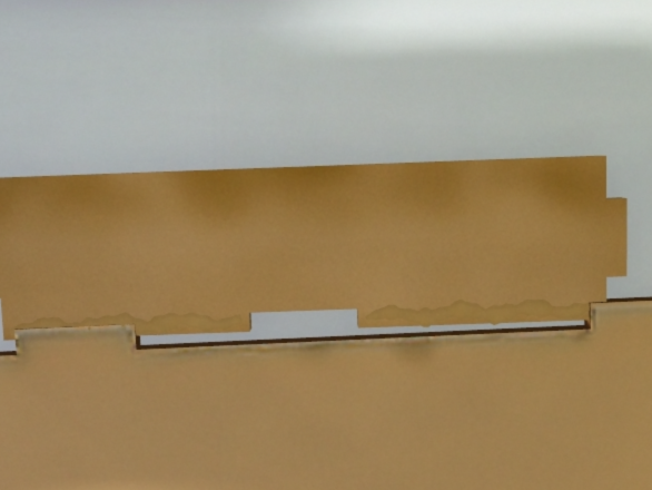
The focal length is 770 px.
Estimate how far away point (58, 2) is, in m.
0.098
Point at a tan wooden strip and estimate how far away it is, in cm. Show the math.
Position in the image: (423, 234)
Opposite edges: (299, 167), (304, 310)
Apparent size = √((304 - 299)² + (310 - 167)²) = 143 px
True size ≈ 1.8 cm
Distance = focal length · true size / apparent size = 770 · 1.8 / 143 = 9.7 cm
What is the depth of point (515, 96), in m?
0.099
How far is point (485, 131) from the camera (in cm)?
9.9
